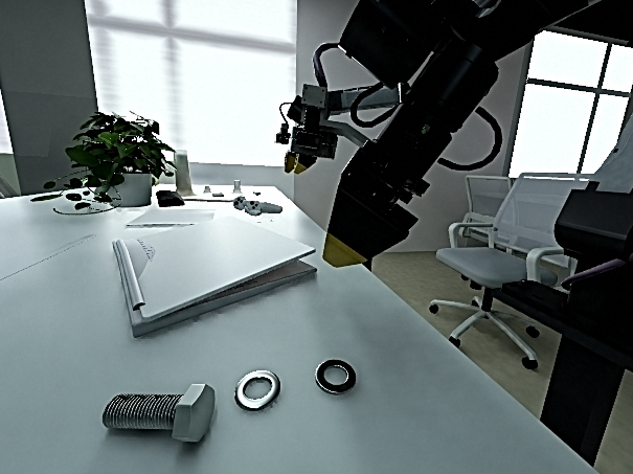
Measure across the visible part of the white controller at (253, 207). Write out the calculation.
Real span ≈ 20.0 cm
Opposite edges: (233, 203), (280, 213)
Span in the image = √((280 − 233)² + (213 − 203)²) = 48 px
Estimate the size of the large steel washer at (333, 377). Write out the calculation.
Real span ≈ 3.6 cm
Opposite edges: (314, 377), (355, 377)
Span in the image = 355 − 314 = 41 px
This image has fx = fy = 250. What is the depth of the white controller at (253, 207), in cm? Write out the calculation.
Depth = focal length × real span ÷ span in the image = 250 × 20.0 ÷ 48 = 104.2 cm
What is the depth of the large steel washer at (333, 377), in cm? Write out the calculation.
Depth = focal length × real span ÷ span in the image = 250 × 3.6 ÷ 41 = 22.0 cm
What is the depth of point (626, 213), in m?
0.235
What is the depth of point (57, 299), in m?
0.327
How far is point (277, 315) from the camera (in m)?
0.315
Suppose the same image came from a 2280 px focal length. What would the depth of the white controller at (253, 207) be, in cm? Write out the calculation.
Depth = focal length × real span ÷ span in the image = 2280 × 20.0 ÷ 48 = 950.0 cm
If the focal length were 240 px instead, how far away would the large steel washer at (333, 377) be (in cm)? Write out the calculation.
Depth = focal length × real span ÷ span in the image = 240 × 3.6 ÷ 41 = 21.1 cm
